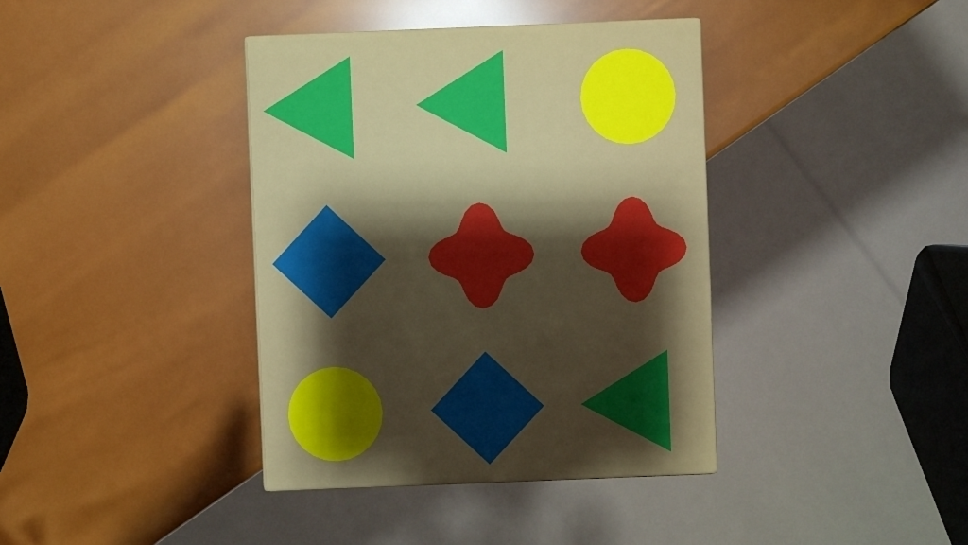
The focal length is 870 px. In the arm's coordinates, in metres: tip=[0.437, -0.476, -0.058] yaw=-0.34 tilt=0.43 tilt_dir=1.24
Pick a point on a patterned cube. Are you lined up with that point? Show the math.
Patterned cube: pixel (461, 275)
Where the gripper would land: (459, 312)
Offset right in the image ≈ 0.000 m
Offset up in the image ≈ 0.004 m
Image right, in the arm's axes = (cos(yaw), sin(yaw)) = (cos(-0.34), sin(-0.34)) = (0.943, -0.333)
Image up, in the arm's axes = (-sin(yaw), cos(yaw)) = (0.333, 0.943)
Move = offset right × image right + offset up × image up = 0.000 × (0.943, -0.333) + 0.004 × (0.333, 0.943) = (0.001, 0.004) m
Target = tip + move = (0.437, -0.476) + (0.001, 0.004) = (0.438, -0.472) m
Distance to move = √(0.001² + 0.004²) = 0.004 m
Lined up (within 0.02 m)? 0.004 < 0.02, so yes
